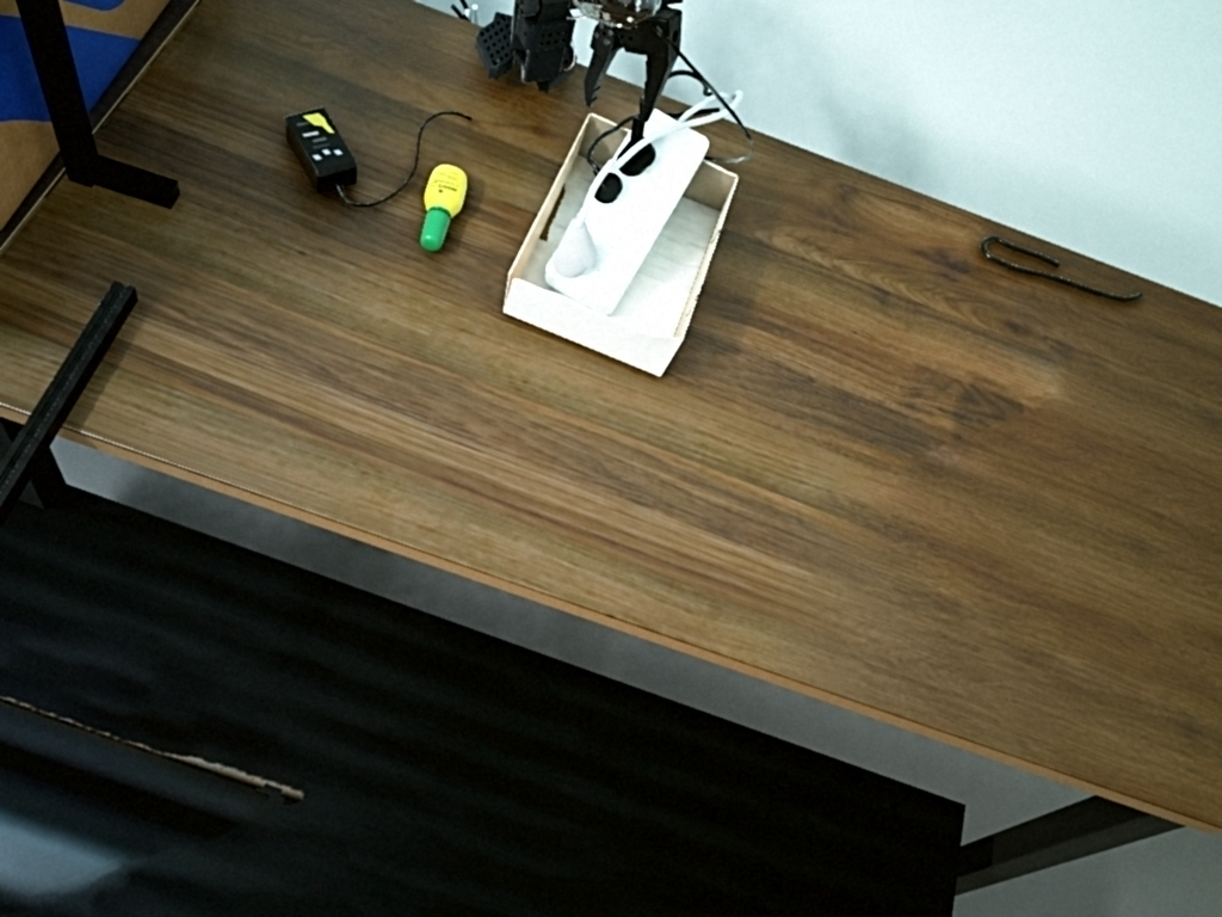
1. What is the real-world size of the adapter at pixel <310, 147> at its longest? Answer in a sentence.
My estimate is 3.6 inches.
2. How far away does the adapter at pixel <310, 147> sit from the point where this was shot? Tell me briefly.
44.0 inches or so.
3. Width of the adapter at pixel <310, 147> please. Answer in a sentence.
I'd say 2.0 inches.
4. Estimate how far from the lens the yellow bottle at pixel <450, 190> is. Tell me briefly.
Maybe 44.8 inches.
